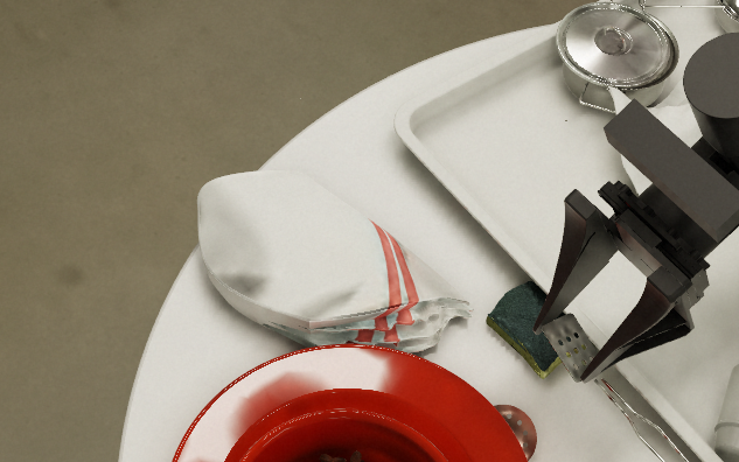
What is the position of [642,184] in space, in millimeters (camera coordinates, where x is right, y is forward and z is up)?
(220, 1103, 37)

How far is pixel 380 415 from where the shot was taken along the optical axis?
0.931 metres

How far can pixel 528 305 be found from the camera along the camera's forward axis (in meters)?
1.040

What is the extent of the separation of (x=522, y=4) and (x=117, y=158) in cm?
73.1

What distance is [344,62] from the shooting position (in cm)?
219.7

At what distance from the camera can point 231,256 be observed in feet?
3.386

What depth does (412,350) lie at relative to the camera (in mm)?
1019

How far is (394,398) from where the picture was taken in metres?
0.990

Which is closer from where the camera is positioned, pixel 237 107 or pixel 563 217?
pixel 563 217

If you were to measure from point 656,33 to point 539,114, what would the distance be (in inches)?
4.87

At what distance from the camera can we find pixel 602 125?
1.166 meters

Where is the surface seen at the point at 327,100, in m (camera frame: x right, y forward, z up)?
(-0.066, 2.147, 0.205)

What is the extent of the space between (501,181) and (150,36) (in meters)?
1.215

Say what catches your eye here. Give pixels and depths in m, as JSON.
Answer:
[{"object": "white towel", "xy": [288, 230], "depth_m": 1.035}, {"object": "slotted metal spatula", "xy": [550, 330], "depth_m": 0.918}]

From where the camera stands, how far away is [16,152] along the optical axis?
2.060m

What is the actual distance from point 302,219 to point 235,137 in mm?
1072

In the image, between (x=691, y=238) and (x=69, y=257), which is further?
(x=69, y=257)

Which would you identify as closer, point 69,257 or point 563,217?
point 563,217
